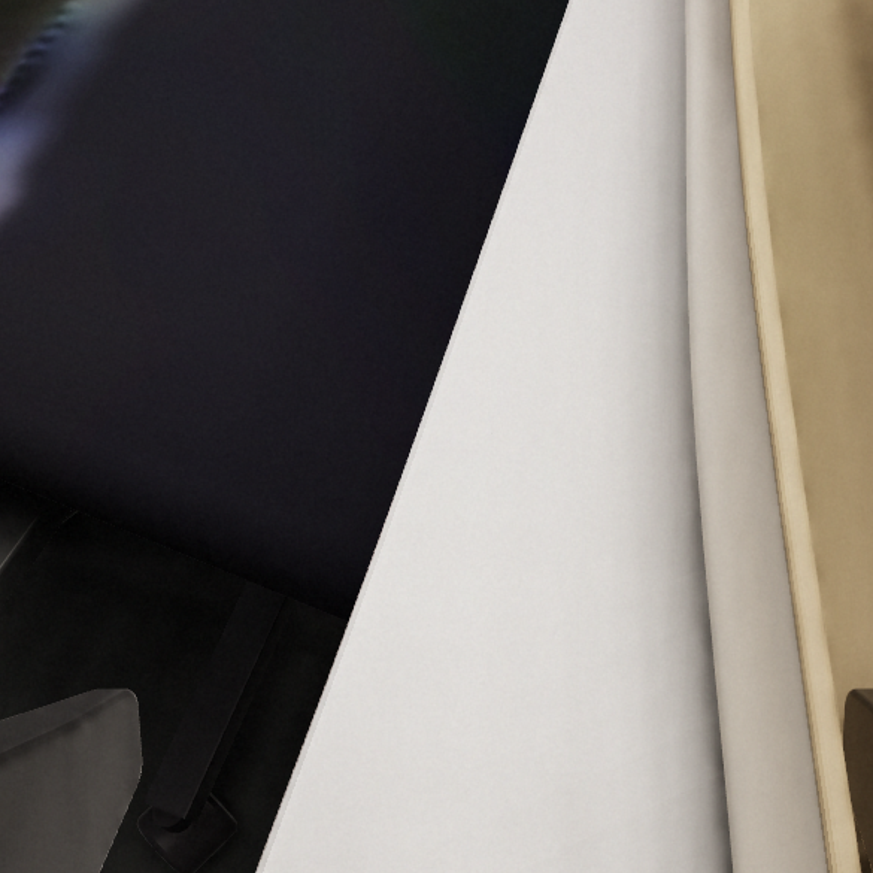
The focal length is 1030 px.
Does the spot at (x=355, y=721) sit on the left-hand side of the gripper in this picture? Yes.
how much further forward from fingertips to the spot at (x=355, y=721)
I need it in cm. 1.8 cm.
